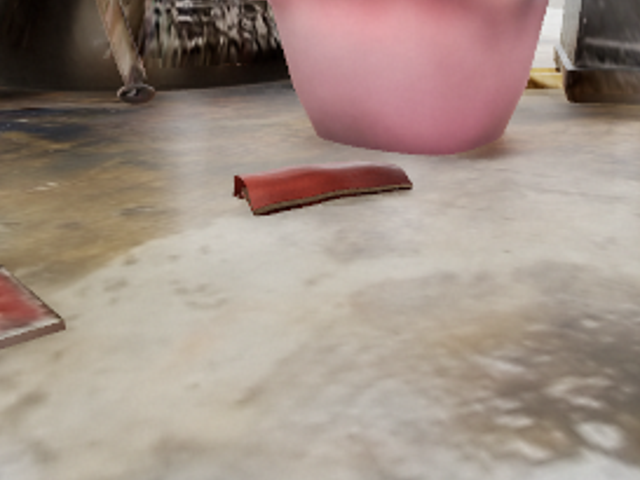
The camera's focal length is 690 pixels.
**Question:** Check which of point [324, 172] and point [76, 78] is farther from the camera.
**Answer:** point [76, 78]

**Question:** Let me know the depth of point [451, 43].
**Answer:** around 0.429 m

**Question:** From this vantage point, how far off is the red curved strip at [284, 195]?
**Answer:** around 0.369 m

